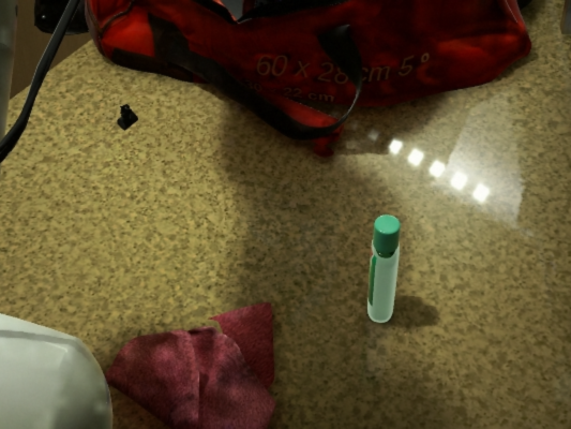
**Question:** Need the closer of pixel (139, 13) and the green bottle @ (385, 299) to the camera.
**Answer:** The green bottle @ (385, 299).

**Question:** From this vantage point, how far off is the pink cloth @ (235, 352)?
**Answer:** 4 ft.

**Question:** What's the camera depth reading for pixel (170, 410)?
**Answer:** 3 ft.

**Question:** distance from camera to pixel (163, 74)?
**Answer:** 4 ft.

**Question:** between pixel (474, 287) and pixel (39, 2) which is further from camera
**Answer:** Pixel (39, 2).

